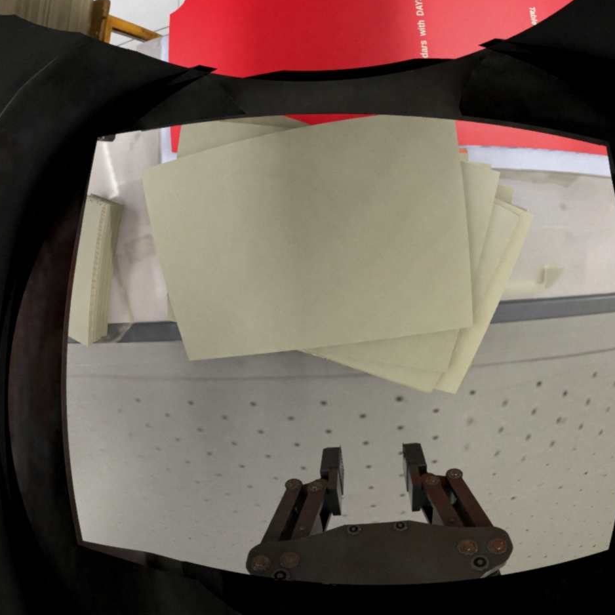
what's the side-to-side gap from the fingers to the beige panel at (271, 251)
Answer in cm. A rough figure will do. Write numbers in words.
left by seven centimetres
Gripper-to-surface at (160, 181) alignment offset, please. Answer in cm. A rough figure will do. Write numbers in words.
left by fifteen centimetres, then up by fourteen centimetres
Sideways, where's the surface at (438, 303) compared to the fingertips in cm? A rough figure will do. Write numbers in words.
right by five centimetres
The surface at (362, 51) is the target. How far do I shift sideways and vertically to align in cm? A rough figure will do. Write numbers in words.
left by zero centimetres, then up by twenty-five centimetres
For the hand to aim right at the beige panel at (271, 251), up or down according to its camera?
up
